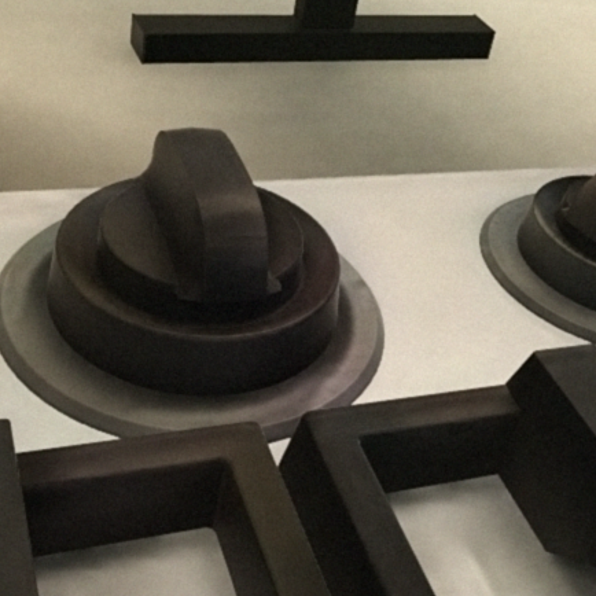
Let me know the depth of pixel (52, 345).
About 5.9 inches from the camera.
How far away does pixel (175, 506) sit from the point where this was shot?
The depth is 5.0 inches.
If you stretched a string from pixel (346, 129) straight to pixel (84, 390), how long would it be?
Around 53.5 inches.
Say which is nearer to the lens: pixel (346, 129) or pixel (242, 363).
Pixel (242, 363) is closest.
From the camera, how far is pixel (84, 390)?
The depth is 5.6 inches.
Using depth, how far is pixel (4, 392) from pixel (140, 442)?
~1.1 inches
